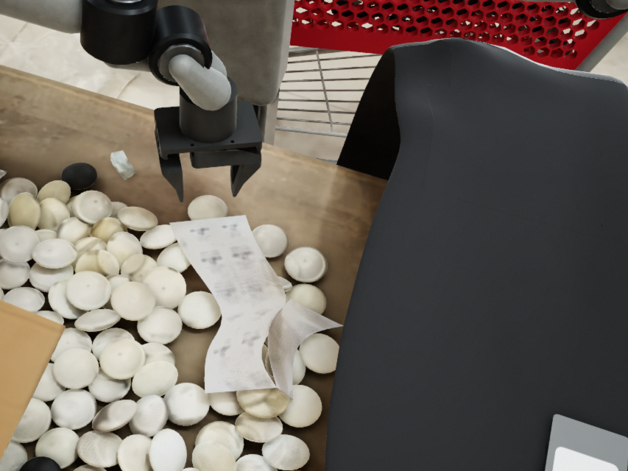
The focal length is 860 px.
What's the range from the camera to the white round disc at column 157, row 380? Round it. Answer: 81 cm.
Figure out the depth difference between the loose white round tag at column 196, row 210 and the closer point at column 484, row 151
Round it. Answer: 21 cm.
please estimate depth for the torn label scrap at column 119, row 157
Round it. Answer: 102 cm.
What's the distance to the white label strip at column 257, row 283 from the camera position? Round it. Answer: 89 cm.
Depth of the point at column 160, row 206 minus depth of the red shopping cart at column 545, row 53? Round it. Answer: -60 cm.
